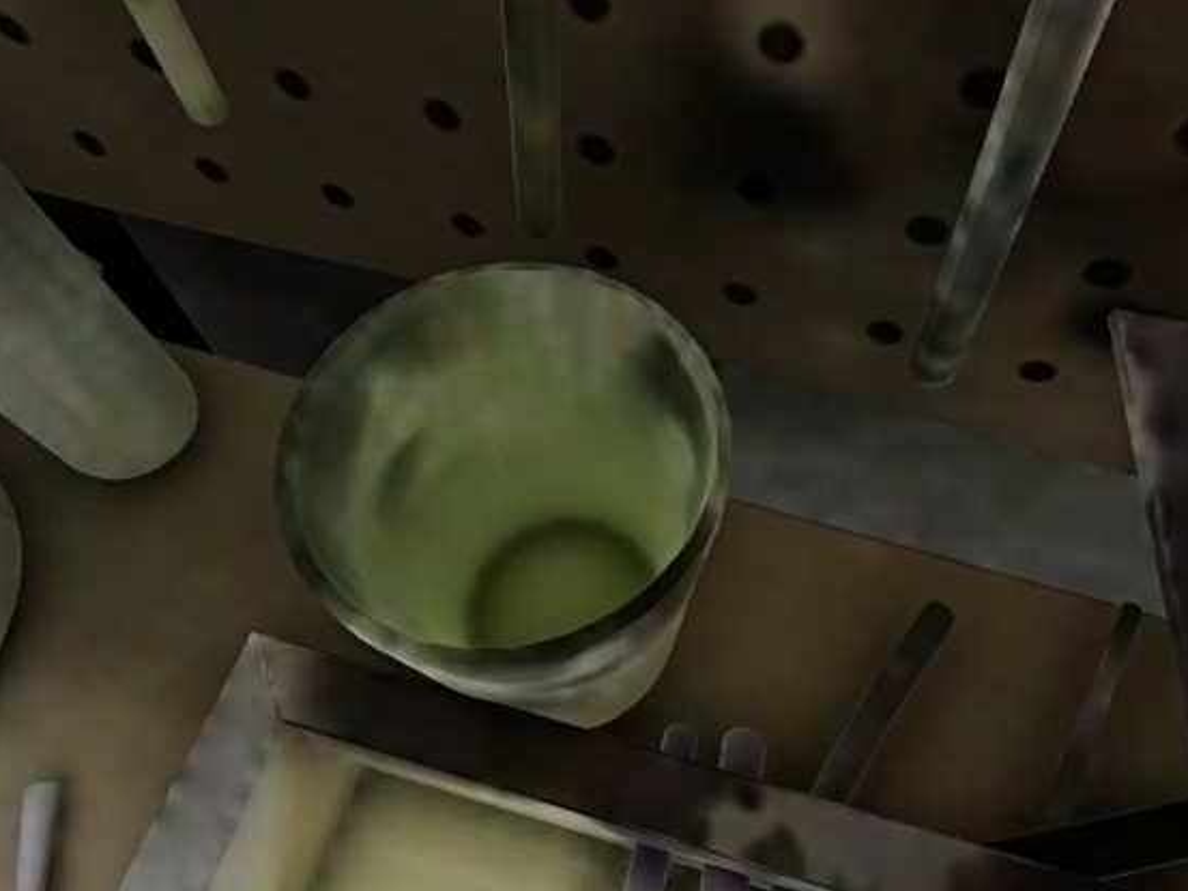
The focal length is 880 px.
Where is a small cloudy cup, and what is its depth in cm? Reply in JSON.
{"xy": [529, 421], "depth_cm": 10.7}
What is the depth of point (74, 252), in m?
0.11
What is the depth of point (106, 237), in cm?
21.3
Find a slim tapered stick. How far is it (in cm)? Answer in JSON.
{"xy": [39, 834], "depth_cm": 10.6}
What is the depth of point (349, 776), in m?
0.10
